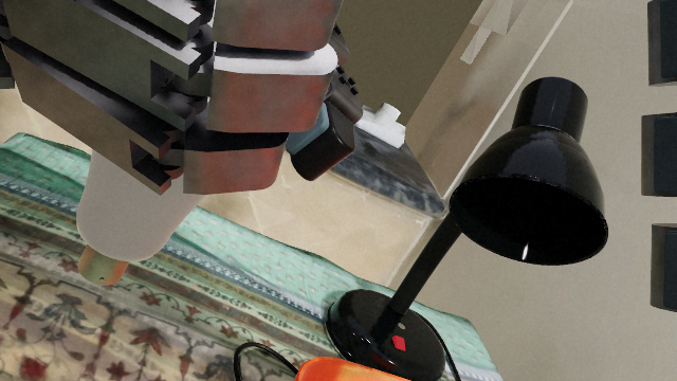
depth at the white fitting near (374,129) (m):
2.08
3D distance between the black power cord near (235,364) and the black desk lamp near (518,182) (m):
0.32
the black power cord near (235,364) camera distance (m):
0.51
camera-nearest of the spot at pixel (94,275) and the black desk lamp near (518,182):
spot at pixel (94,275)
